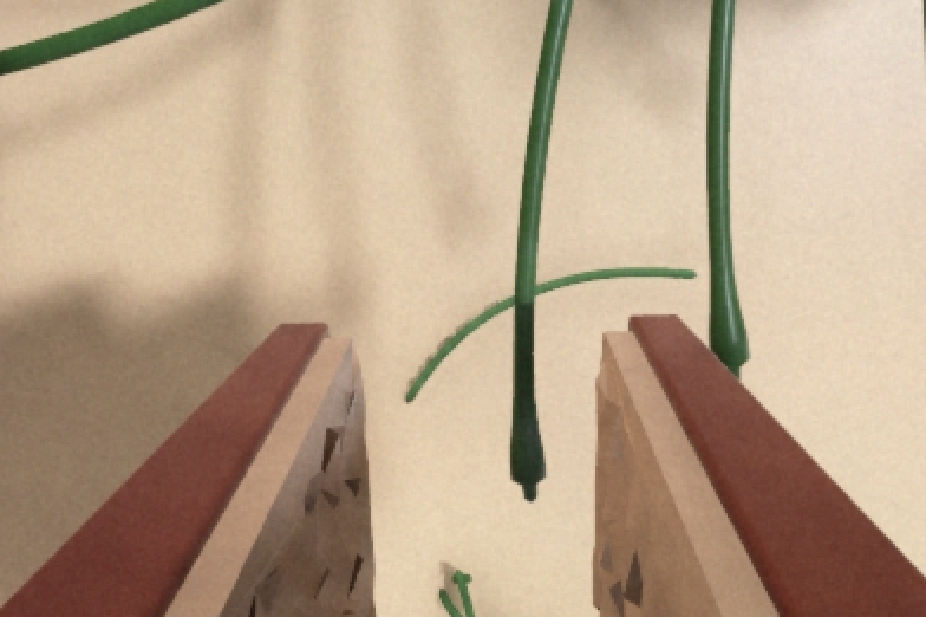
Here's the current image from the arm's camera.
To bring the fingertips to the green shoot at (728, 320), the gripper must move 21 mm right, 8 mm up and 14 mm forward.
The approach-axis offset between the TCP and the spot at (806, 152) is 102 mm.
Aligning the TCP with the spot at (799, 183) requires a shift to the right.
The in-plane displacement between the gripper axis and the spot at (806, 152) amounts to 55 mm right and 13 mm up.
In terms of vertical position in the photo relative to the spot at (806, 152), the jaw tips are further down.
